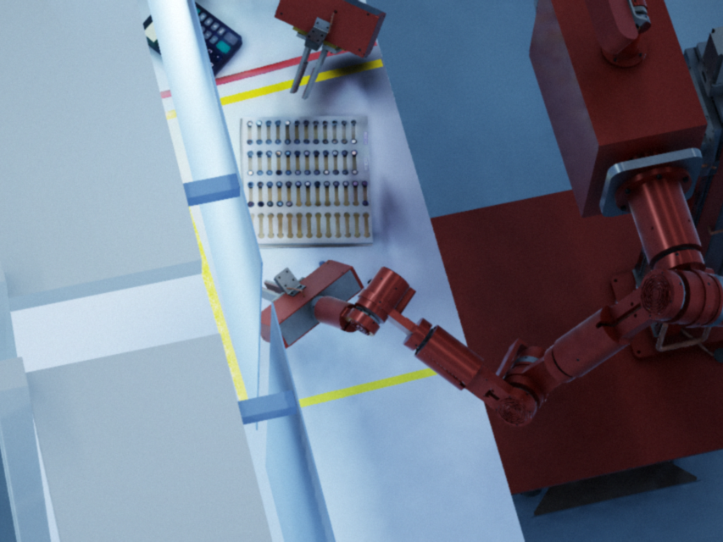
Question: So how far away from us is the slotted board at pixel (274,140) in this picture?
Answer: approximately 4.60 m

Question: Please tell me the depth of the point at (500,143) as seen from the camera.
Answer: approximately 5.48 m

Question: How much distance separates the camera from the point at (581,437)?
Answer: approximately 4.91 m

